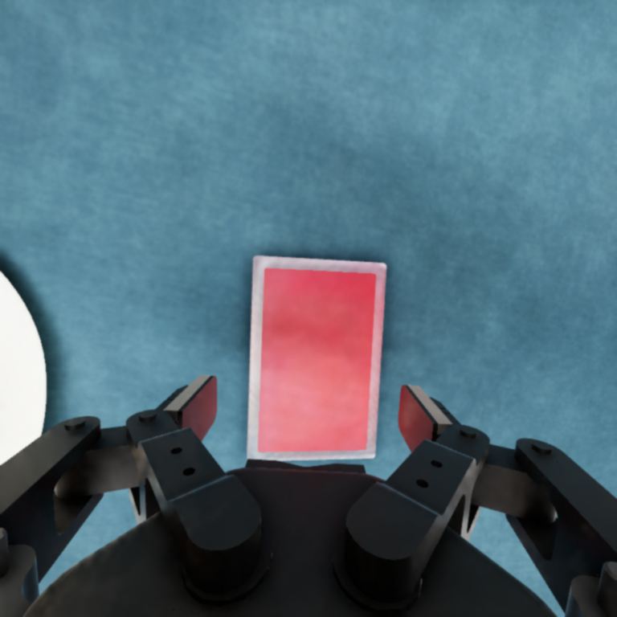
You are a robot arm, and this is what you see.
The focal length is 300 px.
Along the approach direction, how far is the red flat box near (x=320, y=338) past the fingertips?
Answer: 1.6 inches forward.
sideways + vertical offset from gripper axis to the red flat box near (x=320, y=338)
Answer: The alignment correction needed for the red flat box near (x=320, y=338) in the tool frame is 0.3 inches right and 0.7 inches up.
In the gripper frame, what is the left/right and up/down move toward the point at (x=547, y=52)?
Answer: Correction is 5.7 inches right and 7.5 inches up.
